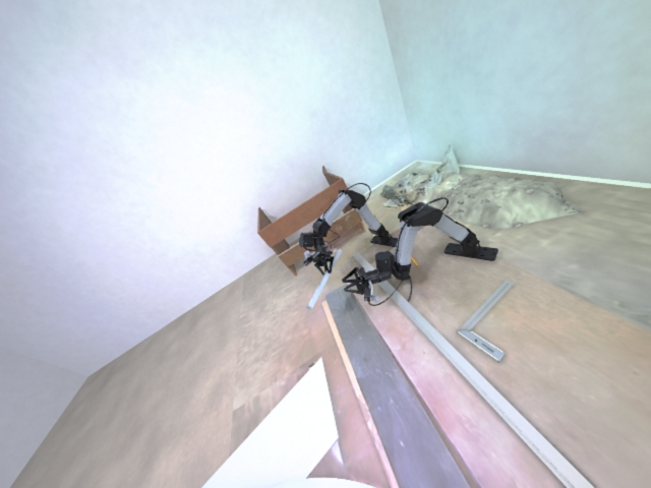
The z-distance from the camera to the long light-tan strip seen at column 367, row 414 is 0.72 metres.
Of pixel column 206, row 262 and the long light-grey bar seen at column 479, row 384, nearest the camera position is the long light-grey bar seen at column 479, row 384.
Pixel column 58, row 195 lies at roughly 1.34 metres from the camera.
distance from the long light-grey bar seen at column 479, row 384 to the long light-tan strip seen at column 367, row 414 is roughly 0.38 metres
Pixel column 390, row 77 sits 1.65 metres from the camera.
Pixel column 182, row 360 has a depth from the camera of 1.46 metres.
